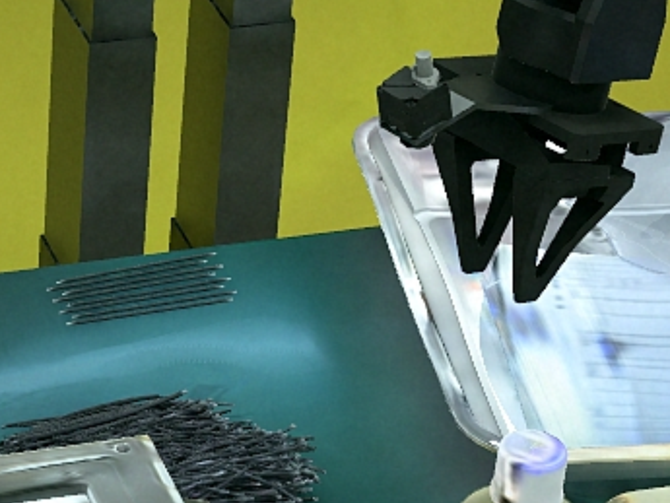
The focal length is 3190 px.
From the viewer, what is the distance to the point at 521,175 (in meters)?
1.50

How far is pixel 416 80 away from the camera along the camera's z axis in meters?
1.46

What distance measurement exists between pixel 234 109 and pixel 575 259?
301 mm

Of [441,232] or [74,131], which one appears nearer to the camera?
[441,232]

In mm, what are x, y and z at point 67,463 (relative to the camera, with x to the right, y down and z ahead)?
(-125, 99, 1485)

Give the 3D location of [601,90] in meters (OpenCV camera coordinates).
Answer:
(0.126, -0.076, 1.509)

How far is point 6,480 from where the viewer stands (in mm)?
1468

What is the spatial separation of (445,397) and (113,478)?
0.25 m

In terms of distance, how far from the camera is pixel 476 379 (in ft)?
5.75

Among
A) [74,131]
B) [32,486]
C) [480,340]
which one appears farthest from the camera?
[74,131]

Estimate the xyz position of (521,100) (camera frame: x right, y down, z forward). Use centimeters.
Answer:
(8.7, -7.1, 149.6)

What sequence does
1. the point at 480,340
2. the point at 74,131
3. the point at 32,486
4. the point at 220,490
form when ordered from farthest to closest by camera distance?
the point at 74,131 → the point at 480,340 → the point at 220,490 → the point at 32,486

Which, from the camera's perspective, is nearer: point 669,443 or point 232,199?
point 669,443

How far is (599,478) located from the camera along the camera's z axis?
1.69 meters

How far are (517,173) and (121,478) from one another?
0.769 ft

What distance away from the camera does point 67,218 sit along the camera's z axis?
2.10 meters

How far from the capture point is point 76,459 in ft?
4.88

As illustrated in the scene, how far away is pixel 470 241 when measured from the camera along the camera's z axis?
1.56 metres

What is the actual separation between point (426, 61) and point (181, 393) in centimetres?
31.4

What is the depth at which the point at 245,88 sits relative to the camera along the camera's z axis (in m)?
2.06

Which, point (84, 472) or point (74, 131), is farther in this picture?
point (74, 131)

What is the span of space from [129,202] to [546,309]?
1.205ft

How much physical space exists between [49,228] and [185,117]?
0.388ft
